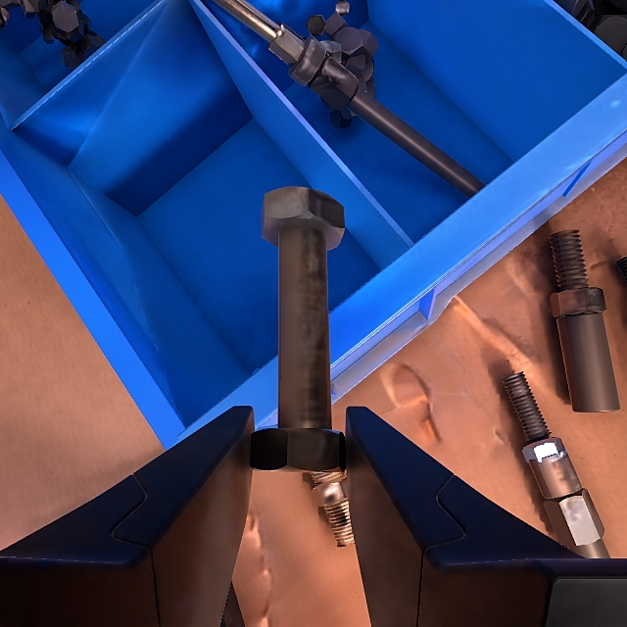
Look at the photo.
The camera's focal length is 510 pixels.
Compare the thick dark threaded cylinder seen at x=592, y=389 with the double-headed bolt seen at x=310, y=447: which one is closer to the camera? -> the double-headed bolt
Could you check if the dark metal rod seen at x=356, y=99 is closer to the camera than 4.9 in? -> no
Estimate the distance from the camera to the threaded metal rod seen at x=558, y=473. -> 10.1 in
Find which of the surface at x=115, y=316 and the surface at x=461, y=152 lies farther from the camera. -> the surface at x=461, y=152
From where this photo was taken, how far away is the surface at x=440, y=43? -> 11.1 in
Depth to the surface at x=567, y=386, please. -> 11.1 in
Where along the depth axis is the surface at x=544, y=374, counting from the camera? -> 11.2 in
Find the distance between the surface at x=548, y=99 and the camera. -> 9.3 in
